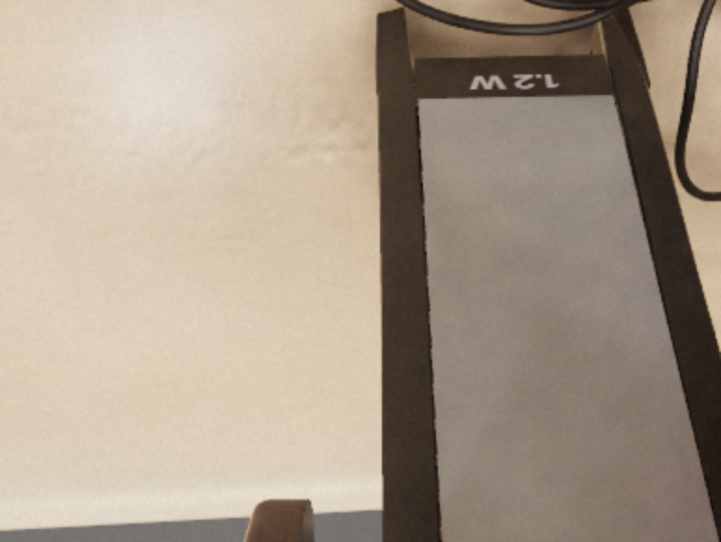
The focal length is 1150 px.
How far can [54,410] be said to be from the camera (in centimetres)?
38.6

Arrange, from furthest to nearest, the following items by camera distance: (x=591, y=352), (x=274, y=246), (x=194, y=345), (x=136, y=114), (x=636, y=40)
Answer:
(x=194, y=345), (x=274, y=246), (x=136, y=114), (x=636, y=40), (x=591, y=352)

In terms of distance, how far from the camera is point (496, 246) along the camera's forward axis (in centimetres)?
23.1

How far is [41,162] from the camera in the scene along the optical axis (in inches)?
12.83

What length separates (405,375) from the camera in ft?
0.686

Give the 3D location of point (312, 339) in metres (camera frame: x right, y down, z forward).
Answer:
(-0.015, 0.022, 0.365)

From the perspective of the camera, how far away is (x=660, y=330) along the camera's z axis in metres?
0.214

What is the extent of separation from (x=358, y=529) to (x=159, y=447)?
1600 mm

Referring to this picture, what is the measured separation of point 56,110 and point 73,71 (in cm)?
1.3

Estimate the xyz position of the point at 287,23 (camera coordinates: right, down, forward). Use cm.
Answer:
(-1.8, -6.3, 29.9)

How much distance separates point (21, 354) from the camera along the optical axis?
0.370 m

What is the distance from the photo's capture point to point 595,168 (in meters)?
0.247

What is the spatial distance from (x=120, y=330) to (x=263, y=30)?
114 mm

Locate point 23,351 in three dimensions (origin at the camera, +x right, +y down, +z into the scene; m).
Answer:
(-0.106, 0.026, 0.369)

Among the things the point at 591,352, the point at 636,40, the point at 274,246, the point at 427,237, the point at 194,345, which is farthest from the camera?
the point at 194,345

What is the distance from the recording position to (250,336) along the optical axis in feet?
1.196

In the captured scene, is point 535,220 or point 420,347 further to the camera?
point 535,220

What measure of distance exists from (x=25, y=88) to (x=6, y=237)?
0.167 feet

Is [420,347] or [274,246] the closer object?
[420,347]

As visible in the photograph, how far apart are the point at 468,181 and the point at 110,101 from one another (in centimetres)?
11.6

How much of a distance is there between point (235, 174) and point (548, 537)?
17.3 cm

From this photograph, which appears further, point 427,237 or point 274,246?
point 274,246

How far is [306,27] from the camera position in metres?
0.300
